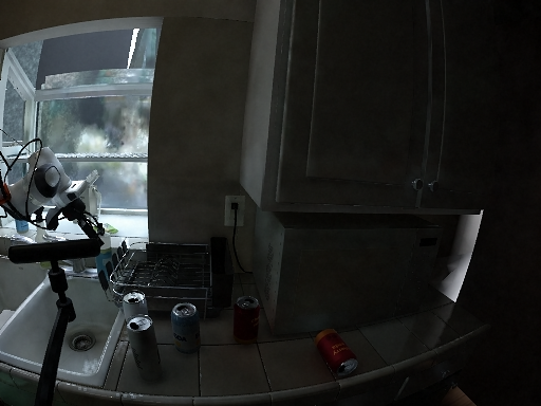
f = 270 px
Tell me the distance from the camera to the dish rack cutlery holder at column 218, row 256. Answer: 95.7 cm or so.
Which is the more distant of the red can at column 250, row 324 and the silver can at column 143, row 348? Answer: That's the red can.
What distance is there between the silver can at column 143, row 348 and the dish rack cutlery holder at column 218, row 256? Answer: About 55.0 cm, straight-line.
